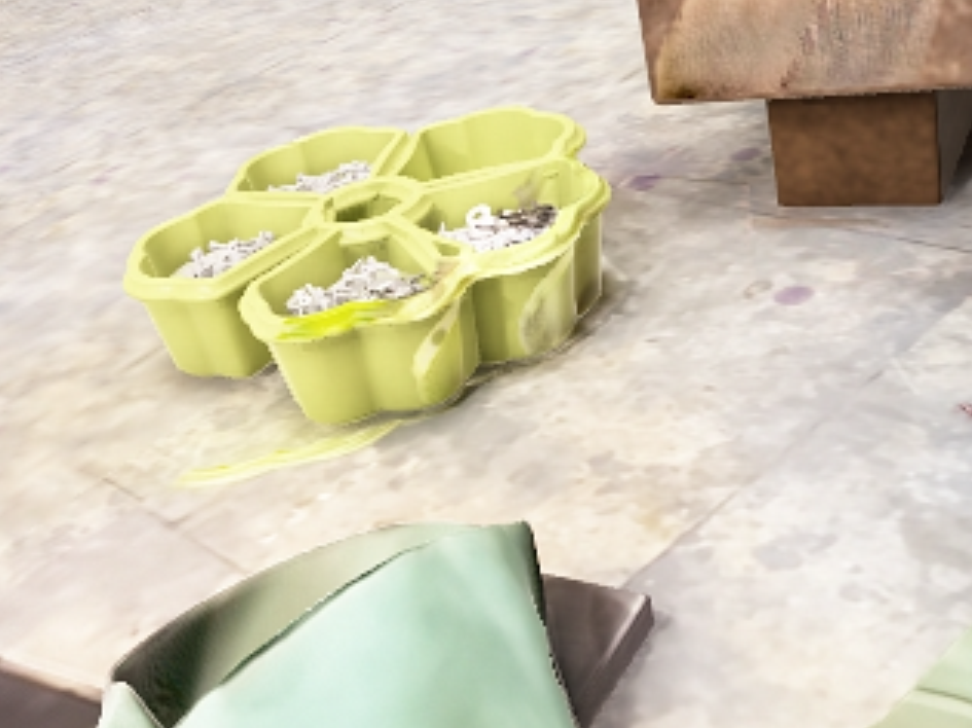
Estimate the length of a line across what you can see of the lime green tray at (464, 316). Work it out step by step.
Real span ~ 20.6 cm
Opposite edges: (148, 312), (601, 225)
Apparent span = sqrt((601 - 148)**2 + (312 - 225)**2) = 461 px
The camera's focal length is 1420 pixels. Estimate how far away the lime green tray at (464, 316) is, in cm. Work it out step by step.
Depth = focal length * real span / apparent span = 1420 * 20.6 / 461 = 63.5 cm
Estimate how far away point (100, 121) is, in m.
1.074
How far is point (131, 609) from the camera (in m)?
0.522
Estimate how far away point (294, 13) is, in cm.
121.8
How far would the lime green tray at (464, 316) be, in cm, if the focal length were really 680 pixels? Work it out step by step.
Depth = focal length * real span / apparent span = 680 * 20.6 / 461 = 30.4 cm
